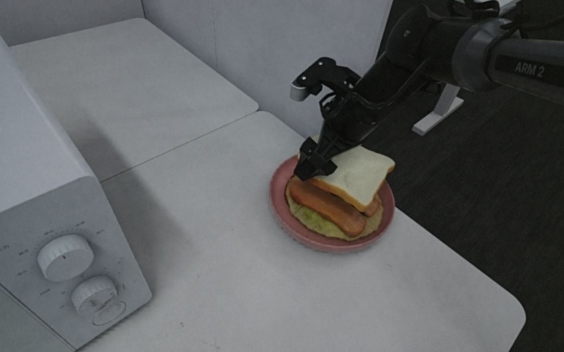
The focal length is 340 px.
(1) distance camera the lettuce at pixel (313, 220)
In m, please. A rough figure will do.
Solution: 0.53
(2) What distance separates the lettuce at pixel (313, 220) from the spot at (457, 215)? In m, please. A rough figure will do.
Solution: 1.28
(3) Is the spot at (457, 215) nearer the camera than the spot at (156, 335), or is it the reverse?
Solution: spot at (156, 335)
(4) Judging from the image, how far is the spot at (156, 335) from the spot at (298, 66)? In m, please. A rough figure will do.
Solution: 0.49
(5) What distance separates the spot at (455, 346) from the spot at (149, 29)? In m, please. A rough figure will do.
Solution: 1.06
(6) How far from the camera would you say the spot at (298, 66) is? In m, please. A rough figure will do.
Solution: 0.63
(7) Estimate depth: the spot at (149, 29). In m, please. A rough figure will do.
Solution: 0.99
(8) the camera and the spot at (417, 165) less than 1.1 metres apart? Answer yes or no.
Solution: no
